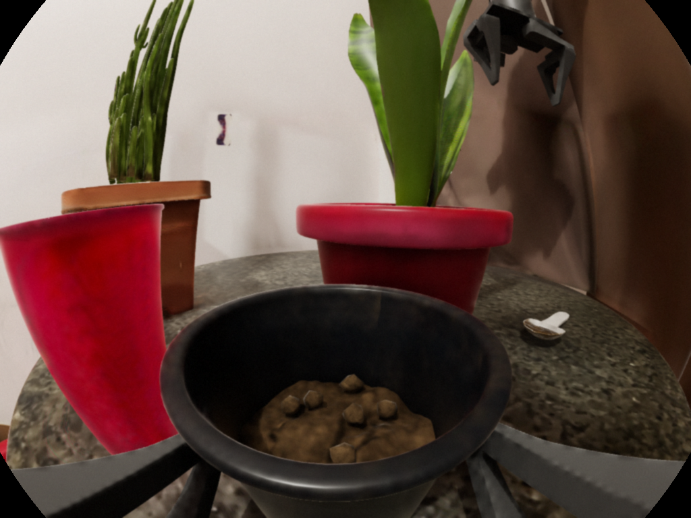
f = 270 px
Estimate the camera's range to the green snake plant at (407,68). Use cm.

about 12.5 cm

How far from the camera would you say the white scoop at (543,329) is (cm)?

about 20.4 cm

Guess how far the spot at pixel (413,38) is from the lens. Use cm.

about 11.4 cm

